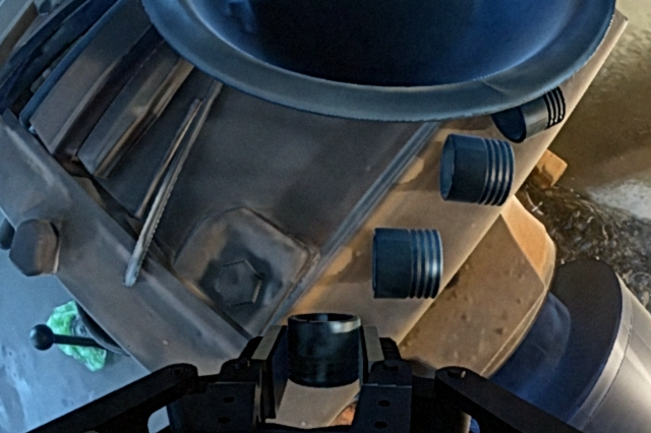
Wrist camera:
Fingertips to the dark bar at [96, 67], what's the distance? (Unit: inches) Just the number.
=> 6.7
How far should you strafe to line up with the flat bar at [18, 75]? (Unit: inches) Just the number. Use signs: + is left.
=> 7.1
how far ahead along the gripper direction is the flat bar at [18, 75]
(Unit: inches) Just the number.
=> 1.5
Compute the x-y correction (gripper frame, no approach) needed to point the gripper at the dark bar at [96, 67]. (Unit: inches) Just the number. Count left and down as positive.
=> [4.4, -5.0]
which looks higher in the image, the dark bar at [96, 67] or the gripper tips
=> the dark bar at [96, 67]
